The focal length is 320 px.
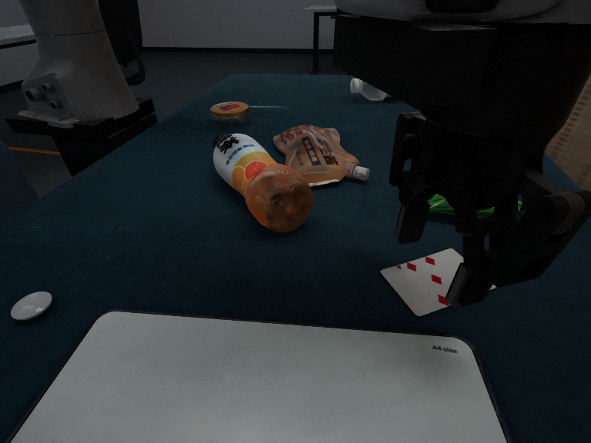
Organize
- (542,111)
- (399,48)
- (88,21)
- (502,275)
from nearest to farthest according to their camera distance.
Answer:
(399,48), (542,111), (502,275), (88,21)

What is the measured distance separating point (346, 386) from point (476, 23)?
0.214 m

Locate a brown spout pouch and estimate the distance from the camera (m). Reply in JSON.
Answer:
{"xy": [325, 151], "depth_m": 0.460}

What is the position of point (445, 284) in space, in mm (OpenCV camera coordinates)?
(134, 56, 282)

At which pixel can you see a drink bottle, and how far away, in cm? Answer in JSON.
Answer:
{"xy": [271, 194], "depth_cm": 31.0}

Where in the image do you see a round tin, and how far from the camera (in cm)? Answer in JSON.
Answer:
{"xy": [219, 121], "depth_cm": 61.1}

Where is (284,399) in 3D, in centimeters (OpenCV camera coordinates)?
(-0.7, 11.4, 20.3)

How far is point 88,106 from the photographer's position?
1.878 ft

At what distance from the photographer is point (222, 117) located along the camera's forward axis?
60.3 cm

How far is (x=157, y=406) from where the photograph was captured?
0.661ft

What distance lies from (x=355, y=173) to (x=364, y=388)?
0.920 feet

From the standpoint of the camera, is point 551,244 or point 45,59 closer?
point 551,244

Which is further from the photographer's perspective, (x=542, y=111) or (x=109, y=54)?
(x=109, y=54)

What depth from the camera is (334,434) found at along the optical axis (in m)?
0.187

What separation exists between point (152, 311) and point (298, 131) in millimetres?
344

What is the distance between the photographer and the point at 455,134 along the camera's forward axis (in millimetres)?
191

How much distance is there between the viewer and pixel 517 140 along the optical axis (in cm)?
15.2

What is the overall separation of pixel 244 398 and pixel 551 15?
0.808 ft

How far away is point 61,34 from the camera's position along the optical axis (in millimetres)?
521

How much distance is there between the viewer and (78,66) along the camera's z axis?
21.43 inches
